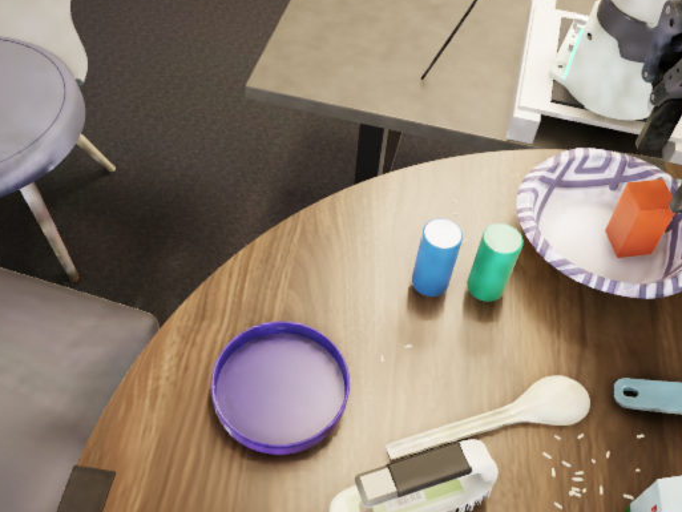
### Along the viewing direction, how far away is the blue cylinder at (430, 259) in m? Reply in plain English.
It's roughly 0.523 metres from the lens.

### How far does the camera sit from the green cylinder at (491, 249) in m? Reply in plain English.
Roughly 0.512 metres from the viewpoint.

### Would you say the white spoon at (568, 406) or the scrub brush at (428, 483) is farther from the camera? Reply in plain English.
The white spoon is more distant.

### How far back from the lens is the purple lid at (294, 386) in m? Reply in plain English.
Approximately 0.502 metres.

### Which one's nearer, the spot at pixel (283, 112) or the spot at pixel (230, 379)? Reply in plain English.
Closer: the spot at pixel (230, 379)

